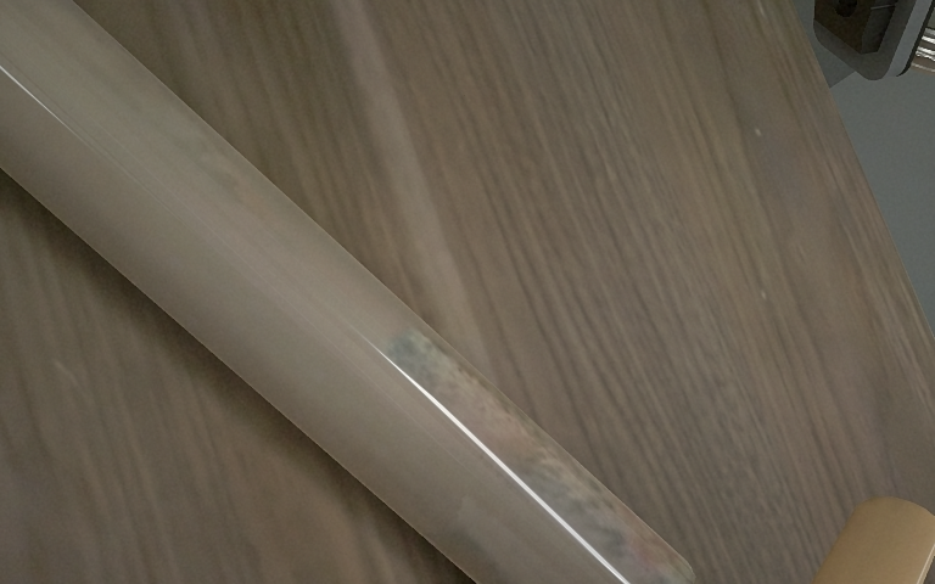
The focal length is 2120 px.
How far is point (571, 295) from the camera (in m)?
0.58
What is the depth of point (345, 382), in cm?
46.4
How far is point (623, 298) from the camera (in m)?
0.59
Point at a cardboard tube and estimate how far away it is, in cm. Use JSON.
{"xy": [151, 189], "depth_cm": 44.7}
